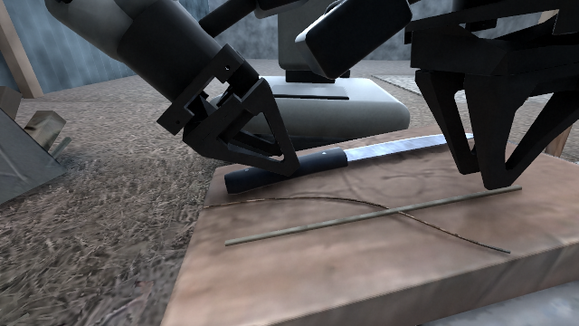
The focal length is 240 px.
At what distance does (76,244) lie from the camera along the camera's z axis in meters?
0.408

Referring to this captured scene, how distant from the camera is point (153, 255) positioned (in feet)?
1.304

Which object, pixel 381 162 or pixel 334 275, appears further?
pixel 381 162

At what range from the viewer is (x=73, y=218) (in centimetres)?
47.1

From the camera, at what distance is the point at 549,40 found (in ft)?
0.392

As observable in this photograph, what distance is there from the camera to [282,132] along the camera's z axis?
0.181 m

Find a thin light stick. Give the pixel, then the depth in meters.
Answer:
[322, 224], 0.157 meters

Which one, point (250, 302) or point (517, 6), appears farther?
point (250, 302)

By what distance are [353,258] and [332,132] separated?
1.412ft

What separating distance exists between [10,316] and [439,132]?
56.7 cm

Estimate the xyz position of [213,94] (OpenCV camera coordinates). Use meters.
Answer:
(-0.527, -0.471, 1.652)

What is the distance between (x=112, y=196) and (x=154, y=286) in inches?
11.34

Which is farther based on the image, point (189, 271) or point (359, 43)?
point (189, 271)

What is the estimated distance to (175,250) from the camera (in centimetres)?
39.7

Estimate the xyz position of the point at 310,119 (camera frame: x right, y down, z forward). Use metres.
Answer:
(0.047, -0.097, 0.529)

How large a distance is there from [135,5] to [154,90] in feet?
6.357

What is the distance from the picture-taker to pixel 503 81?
9.9 cm

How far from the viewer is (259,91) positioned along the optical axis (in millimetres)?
153

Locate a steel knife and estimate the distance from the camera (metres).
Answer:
(317,165), 0.219 metres
